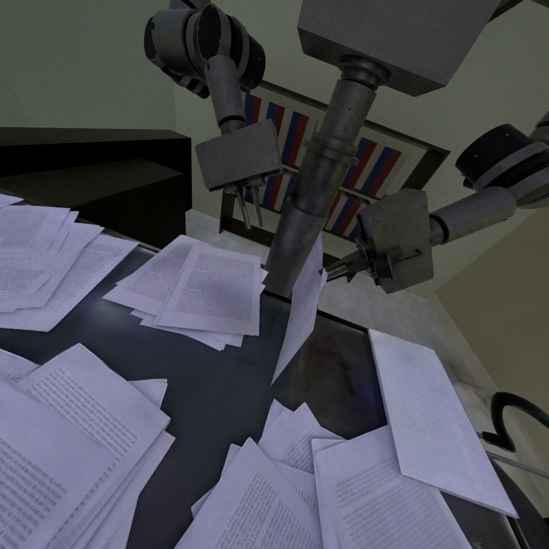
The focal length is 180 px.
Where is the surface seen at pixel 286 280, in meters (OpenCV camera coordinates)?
(0.050, 0.026, 0.759)

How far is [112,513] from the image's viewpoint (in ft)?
0.70

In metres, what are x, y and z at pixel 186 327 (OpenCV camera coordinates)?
(-0.185, 0.111, 0.386)

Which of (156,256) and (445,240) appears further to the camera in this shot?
(156,256)

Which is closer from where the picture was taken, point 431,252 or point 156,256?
point 431,252

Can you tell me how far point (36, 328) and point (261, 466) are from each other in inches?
17.28

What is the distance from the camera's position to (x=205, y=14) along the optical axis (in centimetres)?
28.1

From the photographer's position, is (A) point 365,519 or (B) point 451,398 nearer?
(A) point 365,519

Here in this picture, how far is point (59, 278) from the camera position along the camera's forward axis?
39.2cm

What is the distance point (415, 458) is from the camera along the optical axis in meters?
0.33

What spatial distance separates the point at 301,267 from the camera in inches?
29.24

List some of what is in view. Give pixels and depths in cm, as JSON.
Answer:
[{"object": "white printed sheet", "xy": [307, 285], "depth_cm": 40.8}, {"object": "scattered white printed sheets", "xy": [39, 237], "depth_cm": 45.4}]

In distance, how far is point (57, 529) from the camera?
0.639 ft

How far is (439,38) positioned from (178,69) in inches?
19.78

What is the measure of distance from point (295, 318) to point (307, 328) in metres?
0.15

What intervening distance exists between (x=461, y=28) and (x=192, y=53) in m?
0.47

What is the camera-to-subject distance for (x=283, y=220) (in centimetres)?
62.9

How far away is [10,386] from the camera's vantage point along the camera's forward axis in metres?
0.26
